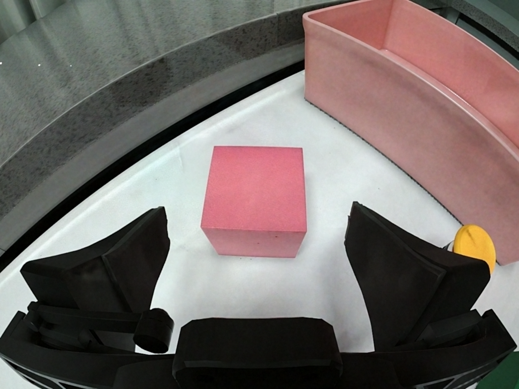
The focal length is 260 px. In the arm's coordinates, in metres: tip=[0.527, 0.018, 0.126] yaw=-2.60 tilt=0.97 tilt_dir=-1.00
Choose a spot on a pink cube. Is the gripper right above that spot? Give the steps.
Pink cube: pixel (248, 216)
Going straight down, the gripper lands at: (258, 261)
Gap right in the picture ≈ -0.004 m
Gap up in the picture ≈ 0.011 m
Picture right, in the arm's axes = (cos(yaw), sin(yaw)) = (cos(-2.60), sin(-2.60)) = (-0.857, -0.516)
Picture up, in the arm's axes = (-sin(yaw), cos(yaw)) = (0.516, -0.857)
Move = gap right × picture right + gap up × picture up = -0.004 × (-0.857, -0.516) + 0.011 × (0.516, -0.857) = (0.009, -0.007) m
Goal = tip + move = (0.527, 0.018) + (0.009, -0.007) = (0.536, 0.011) m
Length of the move = √(0.009² + (-0.007)²) = 0.011 m
Lined up (within 0.02 m)? 0.011 < 0.02, so yes
